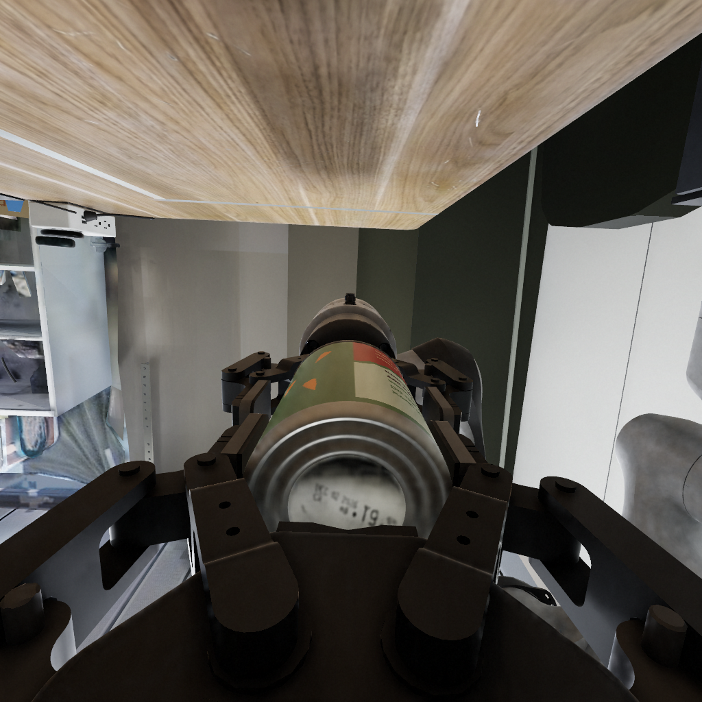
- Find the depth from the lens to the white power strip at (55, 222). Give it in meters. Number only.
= 0.67
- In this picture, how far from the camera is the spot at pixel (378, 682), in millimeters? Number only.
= 50
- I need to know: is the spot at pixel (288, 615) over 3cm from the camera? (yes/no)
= yes
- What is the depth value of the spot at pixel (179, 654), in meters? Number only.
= 0.05
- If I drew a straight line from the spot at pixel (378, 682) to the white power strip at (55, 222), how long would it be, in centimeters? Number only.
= 87
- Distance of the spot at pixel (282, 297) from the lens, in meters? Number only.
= 1.95
